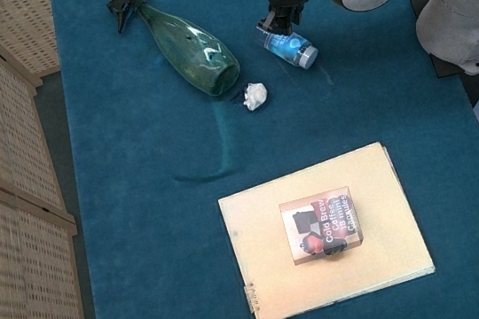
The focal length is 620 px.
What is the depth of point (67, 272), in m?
1.689
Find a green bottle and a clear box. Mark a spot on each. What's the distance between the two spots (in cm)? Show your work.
Green bottle: at (208, 61), depth ≈ 108.0 cm
Clear box: at (306, 235), depth ≈ 95.8 cm
Offset in the image plane ≈ 31.8 cm
Depth offset = 108.0 − 95.8 = 12.2 cm
Distance = √(offset in the image plane² + depth offset²) = √(31.8² + 12.2²) = 34.1 cm
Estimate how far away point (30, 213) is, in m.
1.548
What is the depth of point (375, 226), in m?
1.016
